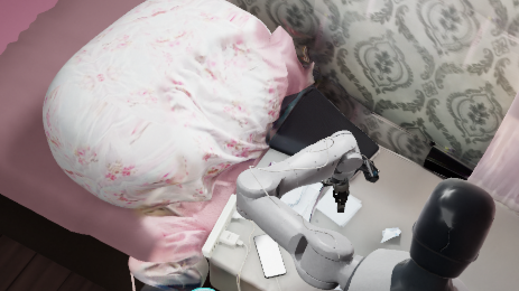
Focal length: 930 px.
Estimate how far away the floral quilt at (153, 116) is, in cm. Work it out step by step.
True size ≈ 74.1 cm
Edges: (78, 183), (261, 22)
Size in the image = sqrt((261 - 78)^2 + (183 - 22)^2) = 244 px
Distance = focal length * true size / size in the image = 930 * 74.1 / 244 = 282.4 cm
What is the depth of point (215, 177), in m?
2.988
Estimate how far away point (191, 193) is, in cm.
288.7
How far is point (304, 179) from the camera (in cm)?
249.6
